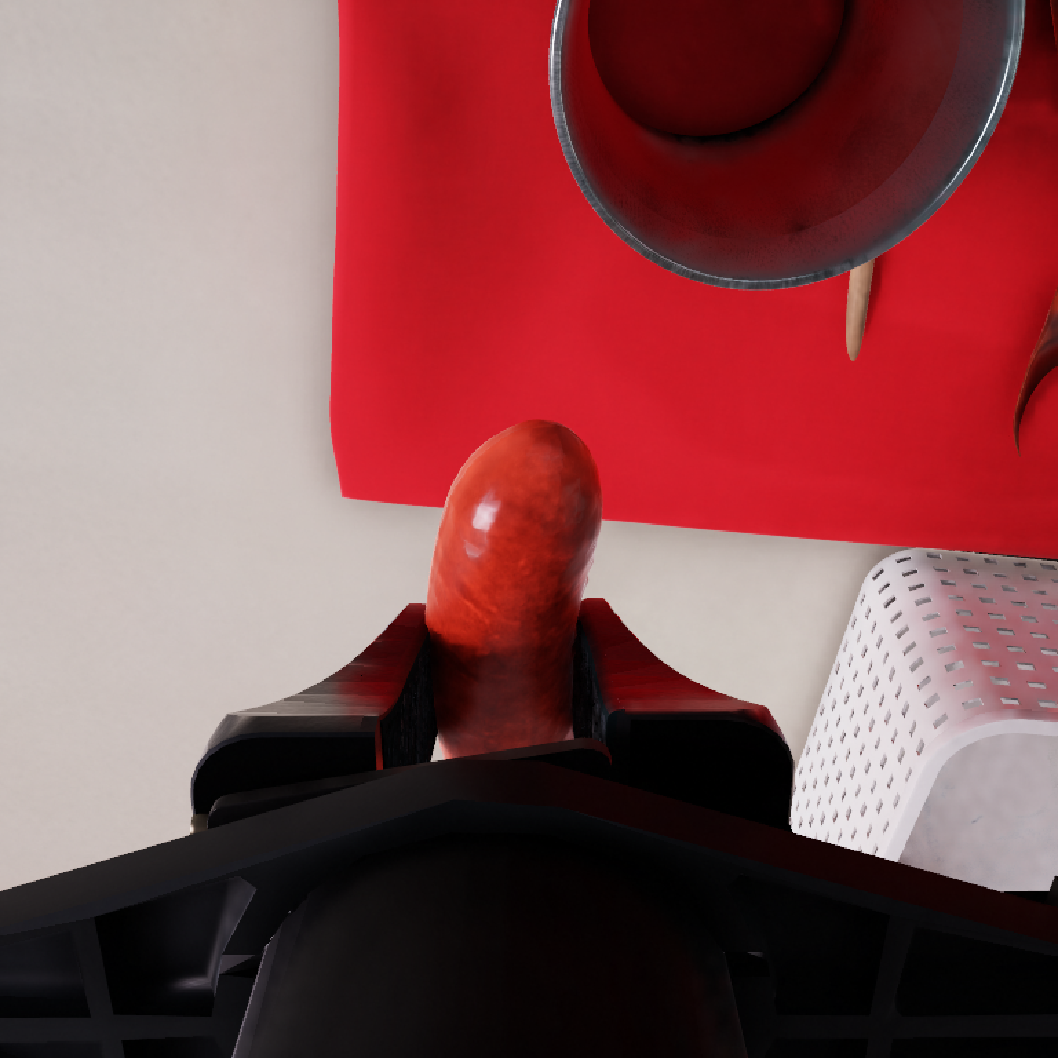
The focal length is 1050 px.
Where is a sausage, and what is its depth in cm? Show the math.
Position in the image: (524, 668)
Edge pixels: (428, 580), (581, 600)
Span in pixels = sqrt((581 - 428)^2 + (600 - 580)^2) = 154 px
True span: about 2.7 cm
Distance from the camera = focal length * true span / span in pixels = 1050 * 2.7 / 154 = 18.4 cm
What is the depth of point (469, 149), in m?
0.24
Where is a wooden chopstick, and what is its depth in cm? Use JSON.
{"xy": [853, 317], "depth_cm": 27.4}
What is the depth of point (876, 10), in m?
0.22
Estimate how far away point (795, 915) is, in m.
0.12
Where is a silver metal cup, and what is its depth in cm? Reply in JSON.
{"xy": [836, 156], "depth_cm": 21.7}
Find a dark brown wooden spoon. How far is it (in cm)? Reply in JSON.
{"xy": [1046, 351], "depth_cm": 27.3}
